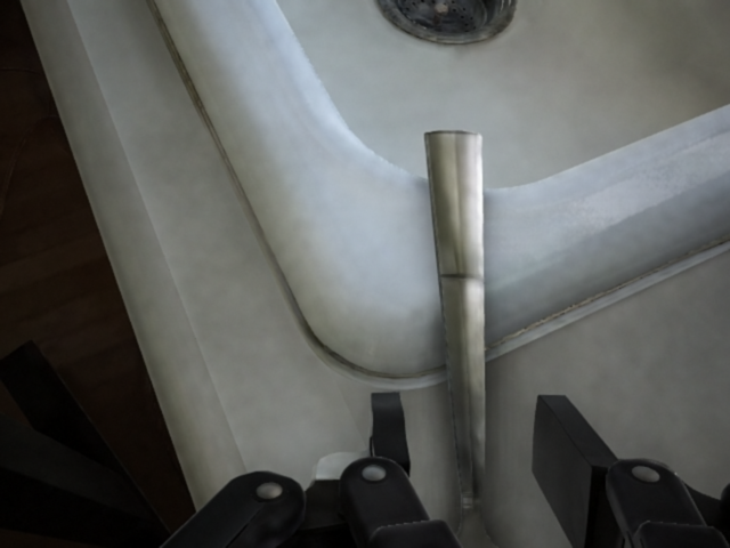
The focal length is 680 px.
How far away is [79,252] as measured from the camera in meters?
1.231

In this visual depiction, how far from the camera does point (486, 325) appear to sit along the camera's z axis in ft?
0.710

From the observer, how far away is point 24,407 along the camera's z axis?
1.032 metres

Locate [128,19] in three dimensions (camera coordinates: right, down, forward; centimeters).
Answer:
(-9.6, -10.2, 27.5)

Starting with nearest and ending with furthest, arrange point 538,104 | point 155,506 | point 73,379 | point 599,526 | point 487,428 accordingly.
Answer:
point 599,526, point 487,428, point 538,104, point 155,506, point 73,379

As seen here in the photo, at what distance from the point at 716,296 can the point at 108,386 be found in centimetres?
106.6

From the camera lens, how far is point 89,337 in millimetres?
1165

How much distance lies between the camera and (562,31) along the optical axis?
52.9 cm

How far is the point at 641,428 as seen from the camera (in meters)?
0.212

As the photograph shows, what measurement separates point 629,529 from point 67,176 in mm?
1353

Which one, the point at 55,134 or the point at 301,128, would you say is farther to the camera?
the point at 55,134

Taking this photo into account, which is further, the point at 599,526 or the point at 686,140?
the point at 686,140

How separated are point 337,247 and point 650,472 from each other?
0.120m

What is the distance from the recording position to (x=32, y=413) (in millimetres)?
1028

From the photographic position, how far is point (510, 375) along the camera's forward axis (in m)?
0.218

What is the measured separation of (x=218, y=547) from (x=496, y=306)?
0.135m

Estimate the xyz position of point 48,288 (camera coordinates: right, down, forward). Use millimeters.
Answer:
(-558, 25, 1200)

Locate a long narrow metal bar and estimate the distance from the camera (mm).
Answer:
(461, 280), 211 mm
